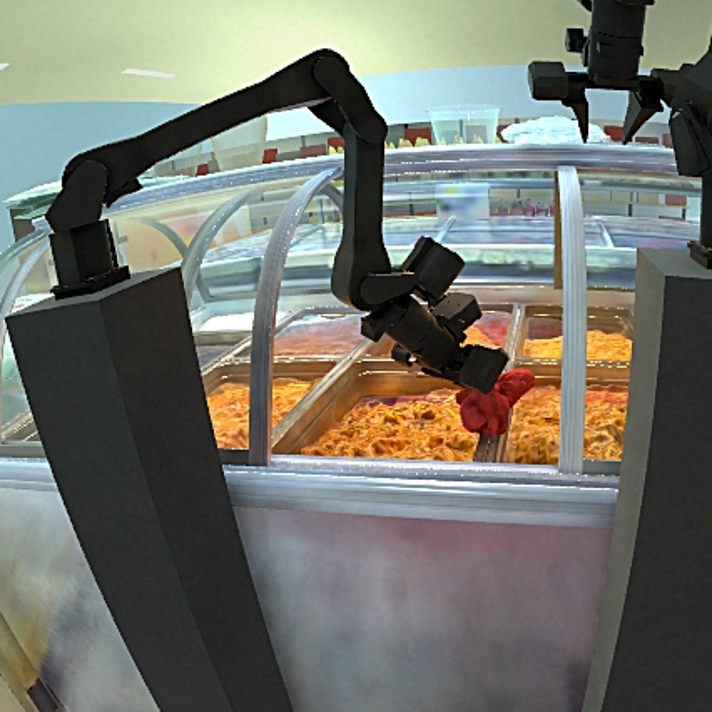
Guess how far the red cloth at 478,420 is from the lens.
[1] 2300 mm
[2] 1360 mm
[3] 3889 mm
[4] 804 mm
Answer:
[4]
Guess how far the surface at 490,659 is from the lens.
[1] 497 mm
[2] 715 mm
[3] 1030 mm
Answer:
[2]
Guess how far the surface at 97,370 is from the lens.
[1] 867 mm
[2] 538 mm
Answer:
[2]
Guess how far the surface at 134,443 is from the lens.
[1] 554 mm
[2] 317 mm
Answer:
[1]
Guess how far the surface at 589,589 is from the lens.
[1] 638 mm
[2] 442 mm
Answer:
[1]
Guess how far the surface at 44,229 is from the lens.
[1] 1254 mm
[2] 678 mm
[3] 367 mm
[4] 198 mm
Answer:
[1]
